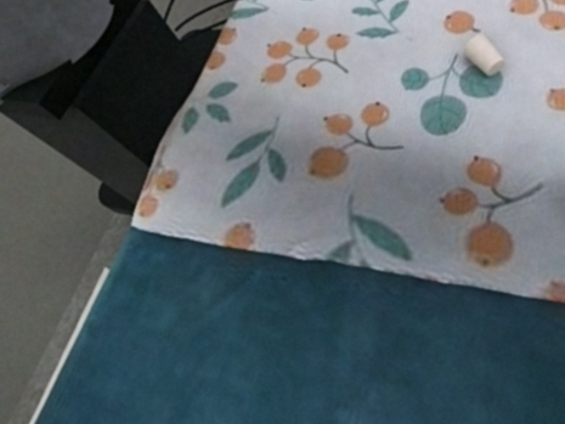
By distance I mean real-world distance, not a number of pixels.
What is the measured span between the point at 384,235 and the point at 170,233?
15.5cm

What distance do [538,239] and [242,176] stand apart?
0.682ft

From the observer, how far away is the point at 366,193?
324mm

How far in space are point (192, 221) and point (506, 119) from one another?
9.24 inches

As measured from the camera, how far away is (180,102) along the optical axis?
579 mm

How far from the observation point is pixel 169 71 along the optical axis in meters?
0.549

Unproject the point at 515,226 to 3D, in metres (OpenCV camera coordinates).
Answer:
(0.144, 0.008, 0.282)

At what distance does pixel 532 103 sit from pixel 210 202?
9.53 inches

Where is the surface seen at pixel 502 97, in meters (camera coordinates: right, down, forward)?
(0.158, -0.082, 0.315)

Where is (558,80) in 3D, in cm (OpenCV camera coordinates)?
(19.6, -9.2, 30.4)

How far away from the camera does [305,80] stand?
380 millimetres

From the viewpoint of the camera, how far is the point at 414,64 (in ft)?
1.151

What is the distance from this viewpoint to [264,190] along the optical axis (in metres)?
0.352

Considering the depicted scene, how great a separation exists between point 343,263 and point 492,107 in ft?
0.497

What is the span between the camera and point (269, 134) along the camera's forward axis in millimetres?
371

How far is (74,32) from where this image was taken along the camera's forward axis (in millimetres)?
441

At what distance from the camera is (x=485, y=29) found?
1.120ft

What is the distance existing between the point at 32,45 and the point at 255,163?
0.234 meters
